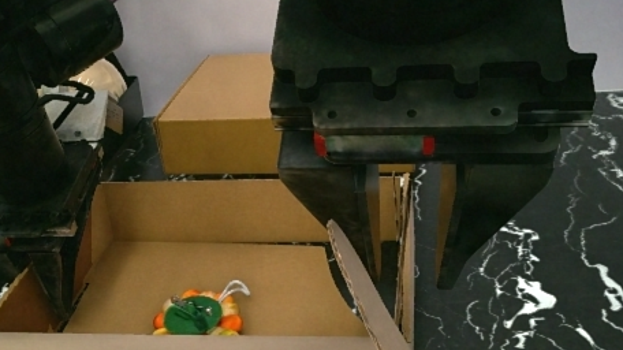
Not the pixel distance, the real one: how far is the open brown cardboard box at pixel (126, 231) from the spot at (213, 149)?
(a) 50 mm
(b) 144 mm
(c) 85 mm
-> b
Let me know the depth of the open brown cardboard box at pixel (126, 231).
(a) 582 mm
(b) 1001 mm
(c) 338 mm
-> a
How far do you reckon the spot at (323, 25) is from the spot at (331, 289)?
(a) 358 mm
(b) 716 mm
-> a
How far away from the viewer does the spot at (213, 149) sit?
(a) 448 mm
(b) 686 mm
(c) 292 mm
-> b
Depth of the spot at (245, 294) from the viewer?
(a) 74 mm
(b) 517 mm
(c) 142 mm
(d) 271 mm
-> b
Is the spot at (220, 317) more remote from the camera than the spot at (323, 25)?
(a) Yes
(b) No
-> a
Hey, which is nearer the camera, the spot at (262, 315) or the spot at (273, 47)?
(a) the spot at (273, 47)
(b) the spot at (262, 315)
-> a
